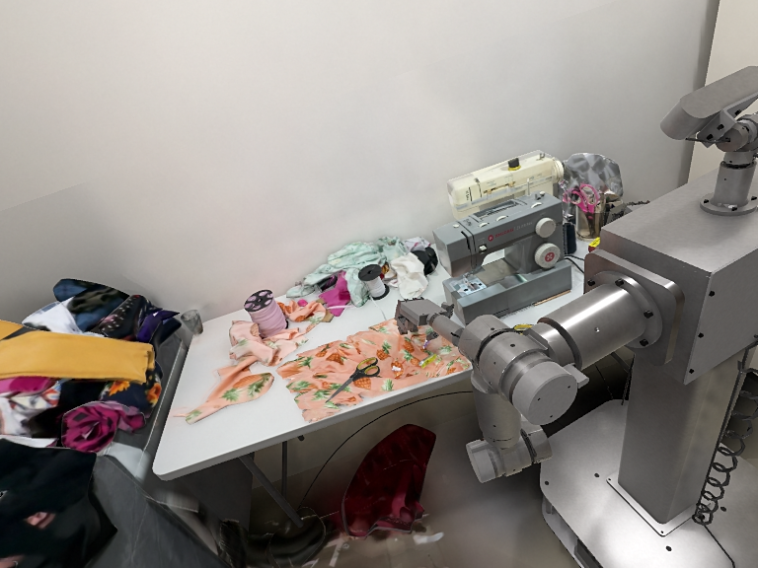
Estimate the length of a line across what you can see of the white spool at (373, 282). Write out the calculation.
Real span ~ 14.1 cm
Edges: (366, 265), (381, 298)
Apparent span = sqrt((381 - 366)**2 + (298 - 265)**2) = 36 px
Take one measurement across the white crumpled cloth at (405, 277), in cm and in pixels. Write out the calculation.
Real span ~ 15.4 cm
Edges: (388, 285), (424, 270)
Apparent span = sqrt((424 - 388)**2 + (285 - 270)**2) = 39 px
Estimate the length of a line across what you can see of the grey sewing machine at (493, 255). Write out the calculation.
Real span ~ 37.5 cm
Edges: (448, 273), (562, 229)
Apparent span = sqrt((562 - 448)**2 + (273 - 229)**2) = 122 px
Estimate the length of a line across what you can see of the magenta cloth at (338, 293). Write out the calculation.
Real span ~ 12.4 cm
Edges: (327, 307), (347, 283)
Apparent span = sqrt((347 - 327)**2 + (307 - 283)**2) = 31 px
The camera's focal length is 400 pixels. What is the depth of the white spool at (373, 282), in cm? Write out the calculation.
Depth = focal length * real span / apparent span = 400 * 14.1 / 36 = 156.7 cm
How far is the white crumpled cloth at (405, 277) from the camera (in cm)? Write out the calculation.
Depth = focal length * real span / apparent span = 400 * 15.4 / 39 = 157.9 cm
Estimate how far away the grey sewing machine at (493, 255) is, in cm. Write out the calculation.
Depth = focal length * real span / apparent span = 400 * 37.5 / 122 = 123.0 cm
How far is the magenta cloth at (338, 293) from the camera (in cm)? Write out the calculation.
Depth = focal length * real span / apparent span = 400 * 12.4 / 31 = 160.0 cm
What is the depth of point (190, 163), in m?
1.397
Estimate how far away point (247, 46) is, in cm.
124.8
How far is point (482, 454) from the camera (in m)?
0.762
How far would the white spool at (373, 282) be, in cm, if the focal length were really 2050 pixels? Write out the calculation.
Depth = focal length * real span / apparent span = 2050 * 14.1 / 36 = 802.9 cm
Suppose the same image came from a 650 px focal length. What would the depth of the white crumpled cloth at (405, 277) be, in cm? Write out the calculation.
Depth = focal length * real span / apparent span = 650 * 15.4 / 39 = 256.7 cm
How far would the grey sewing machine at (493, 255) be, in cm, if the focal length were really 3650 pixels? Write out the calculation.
Depth = focal length * real span / apparent span = 3650 * 37.5 / 122 = 1121.9 cm
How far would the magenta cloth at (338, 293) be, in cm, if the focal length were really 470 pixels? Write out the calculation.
Depth = focal length * real span / apparent span = 470 * 12.4 / 31 = 188.0 cm
